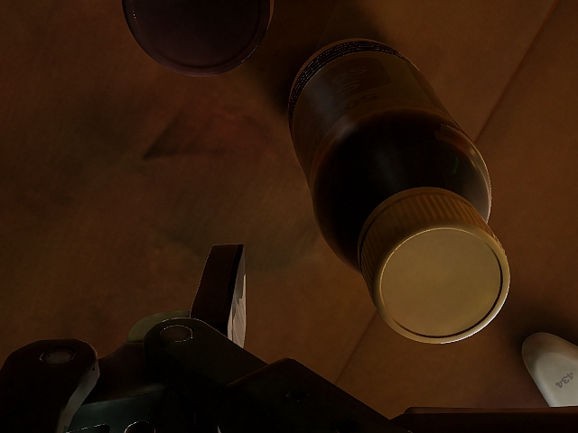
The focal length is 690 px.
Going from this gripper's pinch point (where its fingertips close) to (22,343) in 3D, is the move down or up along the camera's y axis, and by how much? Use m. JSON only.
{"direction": "down", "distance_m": 0.063}

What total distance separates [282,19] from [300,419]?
28.3cm

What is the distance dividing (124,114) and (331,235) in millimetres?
192

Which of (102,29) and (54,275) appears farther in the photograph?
(54,275)

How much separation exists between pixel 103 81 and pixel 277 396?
11.48 inches

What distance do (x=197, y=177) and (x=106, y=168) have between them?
0.158 feet

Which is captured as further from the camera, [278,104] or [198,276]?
[198,276]

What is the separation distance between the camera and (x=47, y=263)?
15.26 inches

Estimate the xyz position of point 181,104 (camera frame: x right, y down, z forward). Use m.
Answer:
(-0.055, -0.058, 0.356)

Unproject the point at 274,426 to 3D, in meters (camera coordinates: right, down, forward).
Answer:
(-0.002, 0.026, 0.086)

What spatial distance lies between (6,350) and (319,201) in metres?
0.28

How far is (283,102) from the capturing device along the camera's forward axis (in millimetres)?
356

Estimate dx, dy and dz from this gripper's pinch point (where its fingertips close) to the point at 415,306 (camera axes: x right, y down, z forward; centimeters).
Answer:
(-0.2, 1.0, -1.1)

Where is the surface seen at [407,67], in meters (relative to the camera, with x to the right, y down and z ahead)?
(0.048, -0.060, 0.275)

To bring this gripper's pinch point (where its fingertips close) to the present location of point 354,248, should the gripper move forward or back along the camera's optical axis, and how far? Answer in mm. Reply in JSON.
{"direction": "forward", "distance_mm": 22}

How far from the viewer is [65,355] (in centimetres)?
11.0

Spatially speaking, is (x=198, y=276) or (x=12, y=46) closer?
(x=12, y=46)

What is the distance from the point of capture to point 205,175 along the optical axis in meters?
0.37

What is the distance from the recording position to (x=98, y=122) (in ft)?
1.18

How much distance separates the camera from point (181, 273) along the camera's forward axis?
39.0cm

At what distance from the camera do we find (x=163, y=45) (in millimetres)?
230

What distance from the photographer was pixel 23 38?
1.127 feet

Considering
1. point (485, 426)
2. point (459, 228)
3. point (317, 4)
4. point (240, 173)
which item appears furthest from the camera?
point (240, 173)

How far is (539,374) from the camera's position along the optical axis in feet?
1.28

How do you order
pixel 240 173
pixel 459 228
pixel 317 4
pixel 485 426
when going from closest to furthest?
pixel 485 426 → pixel 459 228 → pixel 317 4 → pixel 240 173

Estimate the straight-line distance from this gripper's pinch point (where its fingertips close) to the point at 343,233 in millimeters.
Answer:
29

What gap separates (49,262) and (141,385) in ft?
0.98
